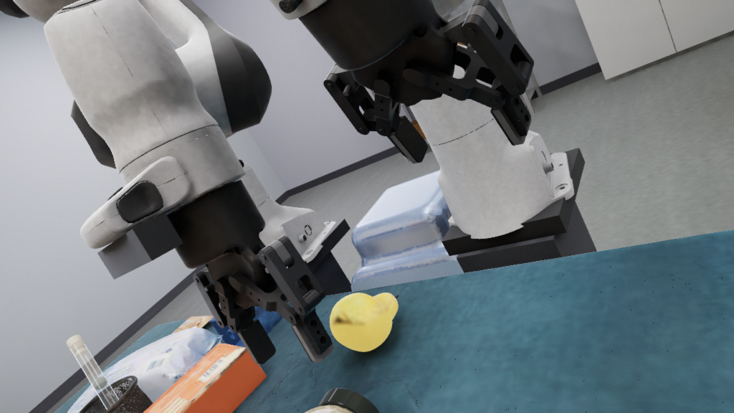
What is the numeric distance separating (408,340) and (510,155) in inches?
10.37

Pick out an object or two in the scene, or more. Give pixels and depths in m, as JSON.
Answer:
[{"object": "yellow pear", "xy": [362, 333], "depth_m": 0.549}, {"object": "clear tube", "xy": [77, 348], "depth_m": 0.685}]

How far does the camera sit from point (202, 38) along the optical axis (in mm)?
478

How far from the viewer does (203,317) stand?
3.257ft

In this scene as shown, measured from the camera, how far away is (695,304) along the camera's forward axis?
39.8 cm

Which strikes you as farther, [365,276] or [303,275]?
[365,276]

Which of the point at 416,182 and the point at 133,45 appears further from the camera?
the point at 416,182

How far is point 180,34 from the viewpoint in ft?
1.673

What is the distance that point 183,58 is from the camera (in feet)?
1.492

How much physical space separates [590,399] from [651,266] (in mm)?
167

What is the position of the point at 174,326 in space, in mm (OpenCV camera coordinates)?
(-430, 268, 1073)

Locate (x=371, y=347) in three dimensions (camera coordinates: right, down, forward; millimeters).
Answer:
(5, 165, 561)

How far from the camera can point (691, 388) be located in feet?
1.103

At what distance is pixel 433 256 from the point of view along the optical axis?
32.93 inches

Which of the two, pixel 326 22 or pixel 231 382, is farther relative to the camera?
pixel 231 382

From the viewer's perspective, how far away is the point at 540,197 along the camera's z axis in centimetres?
62.2

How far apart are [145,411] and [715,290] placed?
0.655 metres

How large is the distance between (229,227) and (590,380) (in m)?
0.314
